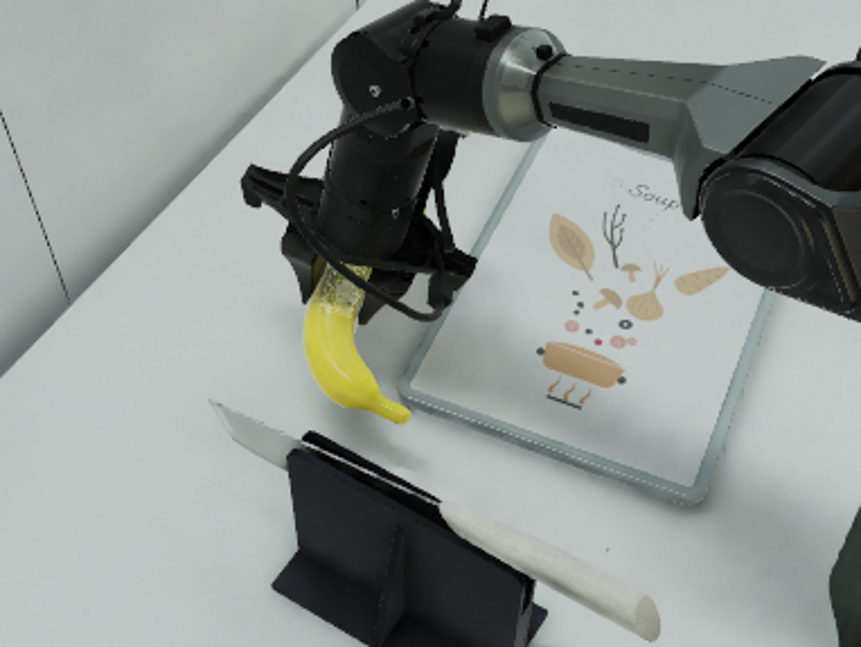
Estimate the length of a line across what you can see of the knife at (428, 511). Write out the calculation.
True size ≈ 29.2 cm
Endpoints: (212, 409), (659, 621)
Size in the image = √((659 − 212)² + (621 − 409)²) = 495 px
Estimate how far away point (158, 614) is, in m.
0.832
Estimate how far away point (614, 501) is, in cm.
89.1
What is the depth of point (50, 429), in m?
0.914
